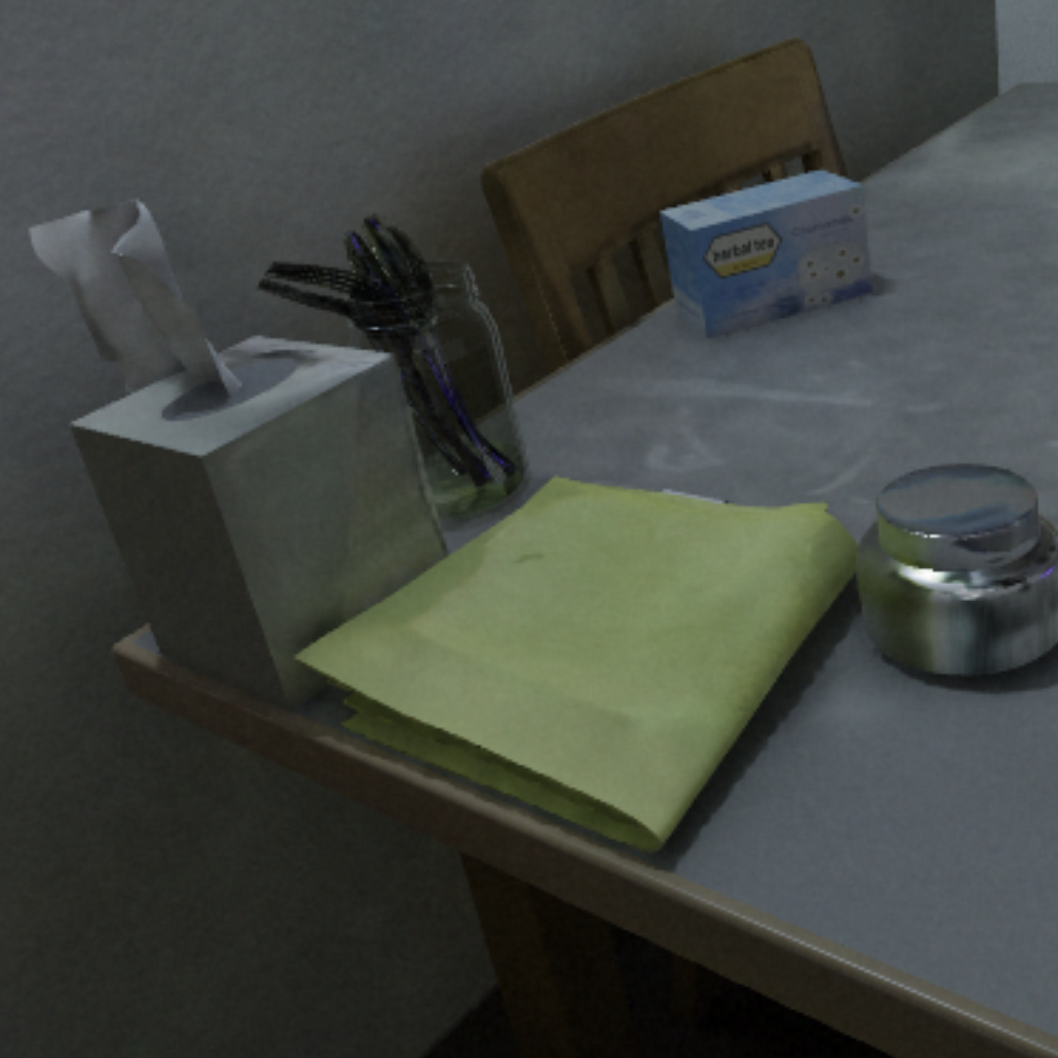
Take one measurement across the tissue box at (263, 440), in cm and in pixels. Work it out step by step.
Real span ≈ 15.1 cm
Endpoints: (94, 486), (406, 402)
Apparent span = sqrt((406 - 94)^2 + (486 - 402)^2) = 323 px
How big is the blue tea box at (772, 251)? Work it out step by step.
Real span ≈ 14.1 cm
Endpoints: (671, 278), (867, 227)
Apparent span = sqrt((867 - 671)^2 + (278 - 227)^2) = 203 px
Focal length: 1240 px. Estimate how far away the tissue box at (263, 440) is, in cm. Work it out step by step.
Depth = focal length * real span / apparent span = 1240 * 15.1 / 323 = 58.0 cm
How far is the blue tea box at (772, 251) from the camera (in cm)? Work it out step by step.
Depth = focal length * real span / apparent span = 1240 * 14.1 / 203 = 86.1 cm
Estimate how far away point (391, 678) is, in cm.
51.7
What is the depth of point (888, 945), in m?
0.380
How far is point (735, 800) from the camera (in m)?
0.450
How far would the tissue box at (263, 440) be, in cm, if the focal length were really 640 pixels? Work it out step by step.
Depth = focal length * real span / apparent span = 640 * 15.1 / 323 = 29.9 cm
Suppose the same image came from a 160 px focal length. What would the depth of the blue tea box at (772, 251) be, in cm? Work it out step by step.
Depth = focal length * real span / apparent span = 160 * 14.1 / 203 = 11.1 cm
